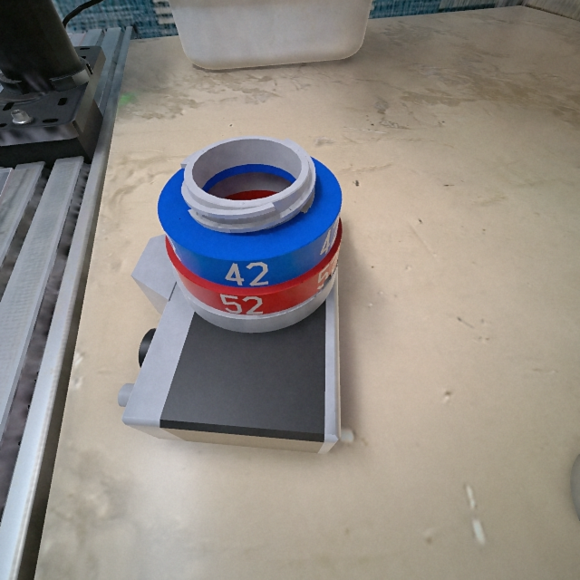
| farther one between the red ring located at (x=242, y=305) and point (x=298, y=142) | Point (x=298, y=142) |
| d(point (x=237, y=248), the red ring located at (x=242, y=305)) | 2.0 cm |
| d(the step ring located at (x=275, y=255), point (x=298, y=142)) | 20.3 cm |
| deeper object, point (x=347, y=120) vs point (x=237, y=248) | Point (x=347, y=120) |
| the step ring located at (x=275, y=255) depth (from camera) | 7.8 cm |
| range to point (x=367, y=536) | 9.5 cm |
